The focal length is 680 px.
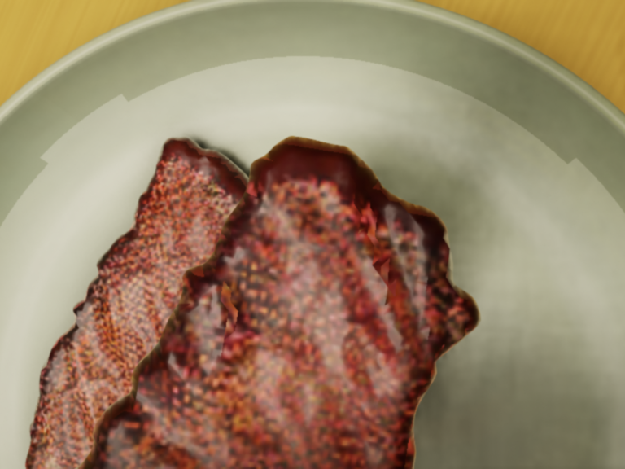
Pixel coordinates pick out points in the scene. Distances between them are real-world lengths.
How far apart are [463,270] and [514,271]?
12mm

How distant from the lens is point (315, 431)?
100mm

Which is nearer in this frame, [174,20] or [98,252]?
[174,20]

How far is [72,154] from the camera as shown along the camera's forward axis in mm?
182

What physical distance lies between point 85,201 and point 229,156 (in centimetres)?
4.2

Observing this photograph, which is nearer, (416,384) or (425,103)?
(416,384)

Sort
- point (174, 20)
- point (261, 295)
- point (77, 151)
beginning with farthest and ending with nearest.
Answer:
point (77, 151), point (174, 20), point (261, 295)

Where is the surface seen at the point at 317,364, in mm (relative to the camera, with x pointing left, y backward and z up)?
(-1, -100, -19)

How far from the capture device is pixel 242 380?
99 mm

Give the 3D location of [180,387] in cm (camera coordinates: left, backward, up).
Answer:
(1.9, -9.7, -2.2)

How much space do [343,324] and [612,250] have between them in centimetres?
9.5

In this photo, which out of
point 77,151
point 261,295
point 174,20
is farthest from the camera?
point 77,151

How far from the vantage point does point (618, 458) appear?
0.169 m

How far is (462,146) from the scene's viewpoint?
0.174 metres

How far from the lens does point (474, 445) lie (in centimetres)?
17.4

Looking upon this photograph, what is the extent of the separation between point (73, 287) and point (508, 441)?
0.400ft

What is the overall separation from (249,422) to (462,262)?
9.2 centimetres

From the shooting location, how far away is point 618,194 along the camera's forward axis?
0.159 m

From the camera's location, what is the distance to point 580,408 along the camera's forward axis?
0.560 ft

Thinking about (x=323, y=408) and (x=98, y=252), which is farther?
(x=98, y=252)

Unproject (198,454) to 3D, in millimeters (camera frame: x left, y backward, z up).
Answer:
(17, -98, -32)

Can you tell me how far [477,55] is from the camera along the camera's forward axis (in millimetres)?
157
